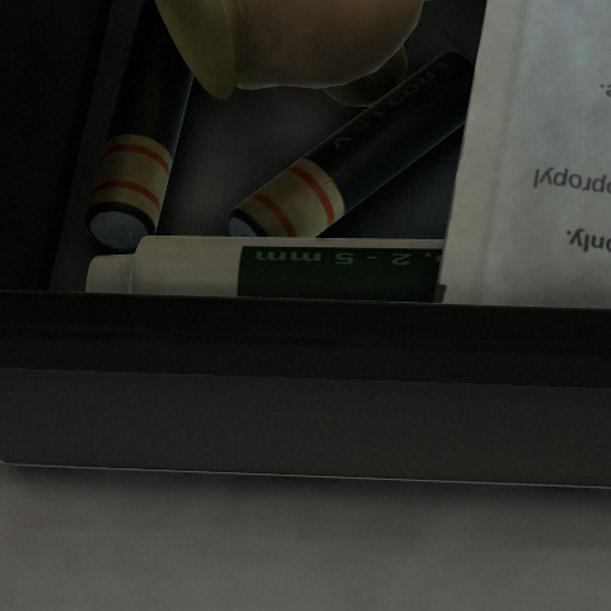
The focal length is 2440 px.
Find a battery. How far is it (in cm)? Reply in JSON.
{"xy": [350, 178], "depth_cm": 34.3}
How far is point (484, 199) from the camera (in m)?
0.317
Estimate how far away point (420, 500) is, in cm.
32.3
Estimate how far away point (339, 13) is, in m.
0.324
